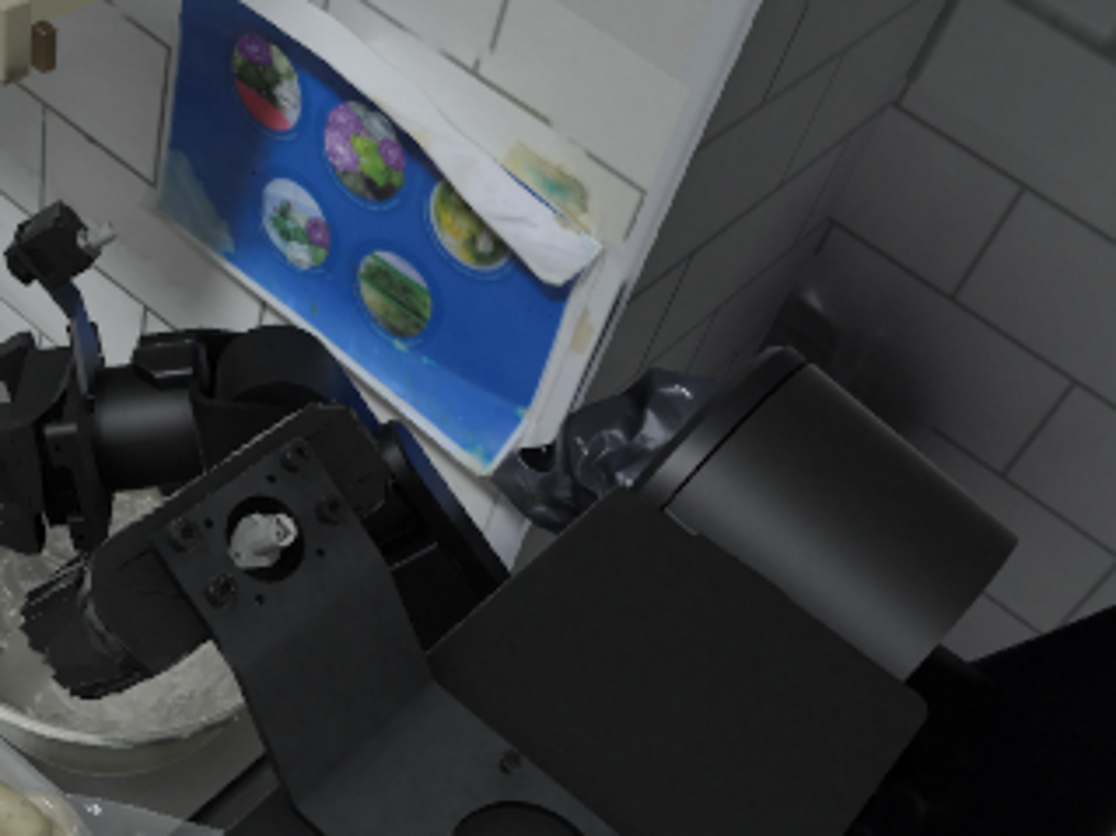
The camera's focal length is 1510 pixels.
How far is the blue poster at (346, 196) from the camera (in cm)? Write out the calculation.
Physical size ≈ 28.5 cm
Endpoints: (175, 52), (549, 367)
Apparent size = √((549 - 175)² + (367 - 52)²) = 489 px
Distance = focal length · physical size / apparent size = 1510 · 28.5 / 489 = 88.0 cm
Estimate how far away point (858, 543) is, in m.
0.47
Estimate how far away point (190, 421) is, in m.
0.65
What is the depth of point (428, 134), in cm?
74.2
